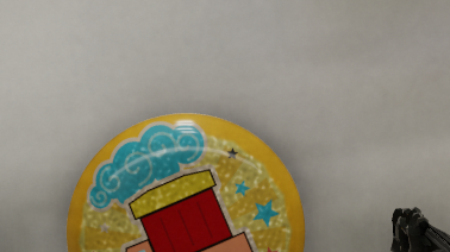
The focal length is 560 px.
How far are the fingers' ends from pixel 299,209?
about 0.8 inches
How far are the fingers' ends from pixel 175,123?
about 0.8 inches
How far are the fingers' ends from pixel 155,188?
about 0.4 inches
